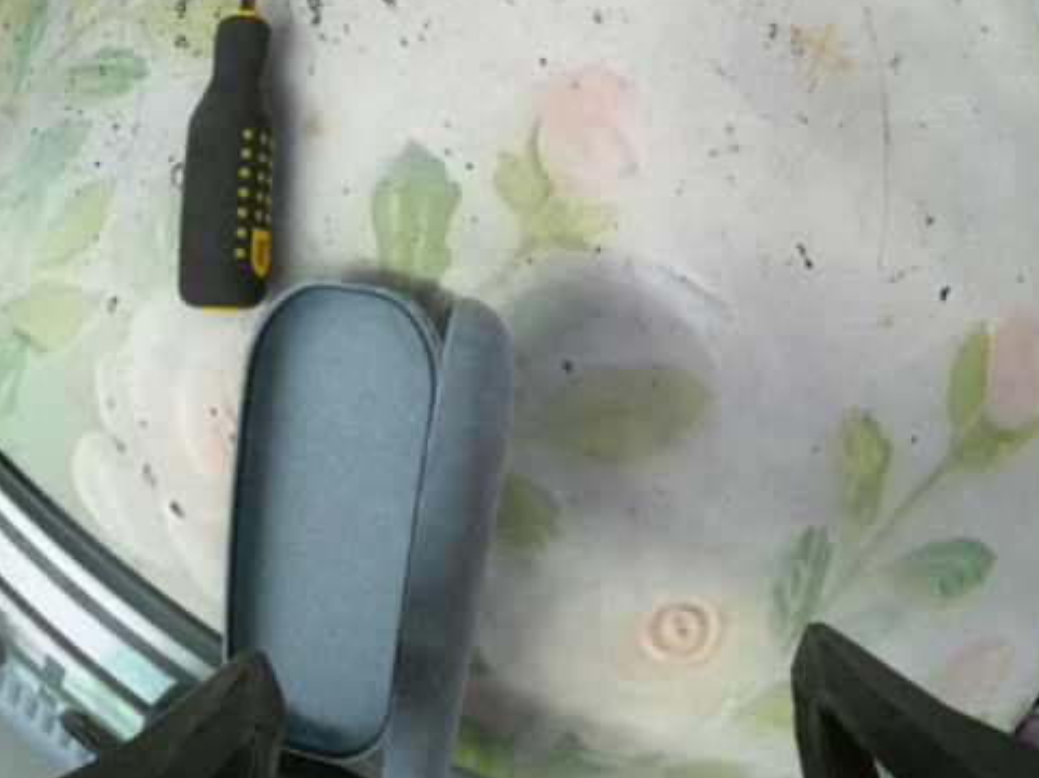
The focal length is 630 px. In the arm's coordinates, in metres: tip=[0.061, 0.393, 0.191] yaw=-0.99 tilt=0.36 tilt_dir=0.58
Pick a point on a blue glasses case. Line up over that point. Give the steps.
Blue glasses case: pixel (383, 467)
Spot straight below the gripper: (526, 512)
Gap right in the image ~ -0.042 m
Gap up in the image ~ 0.016 m
Image right, in the arm's axes = (cos(yaw), sin(yaw)) = (cos(-0.99), sin(-0.99)) = (0.549, -0.836)
Image up, in the arm's axes = (-sin(yaw), cos(yaw)) = (0.836, 0.549)
Move = gap right * image right + gap up * image up = -0.042 * (0.549, -0.836) + 0.016 * (0.836, 0.549) = (-0.010, 0.044) m
Goal = tip + move = (0.061, 0.393) + (-0.010, 0.044) = (0.051, 0.437) m
Distance to move = sqrt((-0.010)**2 + 0.044**2) = 0.045 m
Lined up before moving (within 0.02 m)? 0.045 >= 0.02, so no
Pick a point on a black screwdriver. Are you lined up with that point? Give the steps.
Black screwdriver: pixel (225, 139)
Spot straight below the gripper: (526, 512)
Gap right in the image ~ -0.080 m
Gap up in the image ~ 0.115 m
Image right, in the arm's axes = (cos(yaw), sin(yaw)) = (cos(-0.99), sin(-0.99)) = (0.549, -0.836)
Image up, in the arm's axes = (-sin(yaw), cos(yaw)) = (0.836, 0.549)
Move = gap right * image right + gap up * image up = -0.080 * (0.549, -0.836) + 0.115 * (0.836, 0.549) = (0.052, 0.130) m
Goal = tip + move = (0.061, 0.393) + (0.052, 0.130) = (0.113, 0.523) m
Distance to move = sqrt(0.052**2 + 0.130**2) = 0.140 m
Lined up (within 0.02 m)? 0.140 >= 0.02, so no
